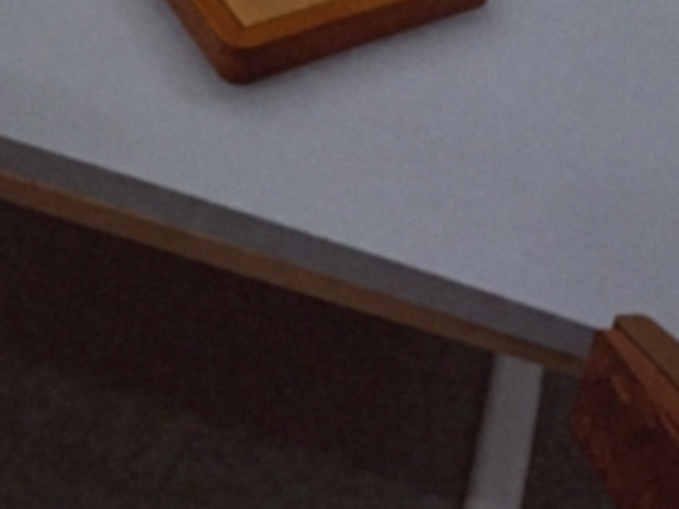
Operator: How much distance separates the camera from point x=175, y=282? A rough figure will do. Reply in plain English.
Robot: It's roughly 88 centimeters from the lens.
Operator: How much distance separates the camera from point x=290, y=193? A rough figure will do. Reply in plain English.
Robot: It's roughly 24 centimeters from the lens.
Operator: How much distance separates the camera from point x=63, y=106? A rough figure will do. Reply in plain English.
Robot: It's roughly 24 centimeters from the lens.
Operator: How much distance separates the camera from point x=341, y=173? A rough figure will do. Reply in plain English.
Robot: It's roughly 25 centimeters from the lens.
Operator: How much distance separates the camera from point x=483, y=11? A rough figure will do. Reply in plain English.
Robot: It's roughly 30 centimeters from the lens.
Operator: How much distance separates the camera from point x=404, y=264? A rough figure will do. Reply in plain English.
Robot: It's roughly 23 centimeters from the lens.
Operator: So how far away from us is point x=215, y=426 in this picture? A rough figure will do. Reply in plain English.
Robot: Somewhere near 80 centimeters.
